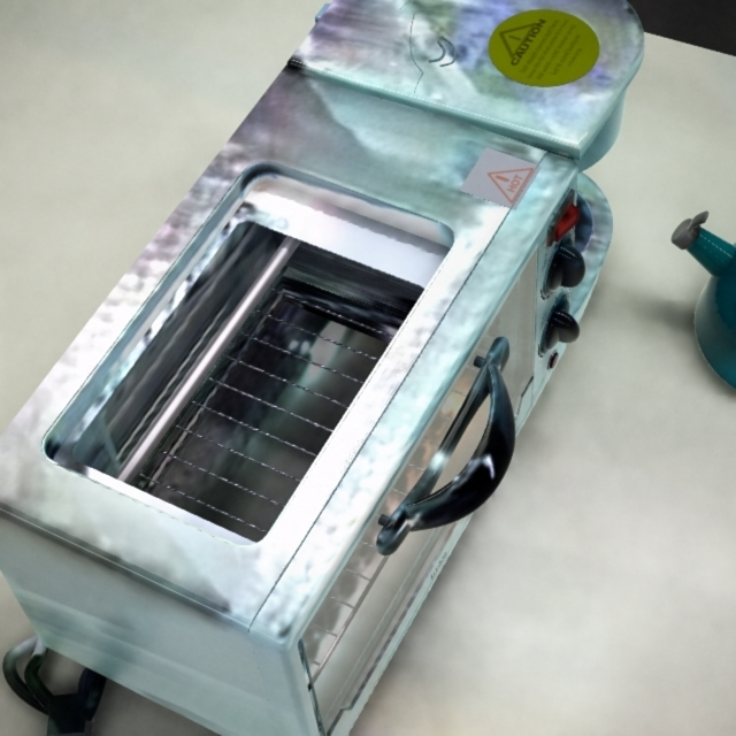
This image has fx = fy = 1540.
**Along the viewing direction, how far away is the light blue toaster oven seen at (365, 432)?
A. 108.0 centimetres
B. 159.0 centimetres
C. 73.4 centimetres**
C

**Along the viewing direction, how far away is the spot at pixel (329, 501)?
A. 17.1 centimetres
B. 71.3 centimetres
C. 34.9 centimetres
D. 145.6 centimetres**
B

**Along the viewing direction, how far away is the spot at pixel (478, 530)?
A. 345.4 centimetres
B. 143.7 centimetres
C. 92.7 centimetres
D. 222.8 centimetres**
C

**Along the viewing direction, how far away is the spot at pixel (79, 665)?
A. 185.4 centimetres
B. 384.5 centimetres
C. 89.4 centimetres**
C

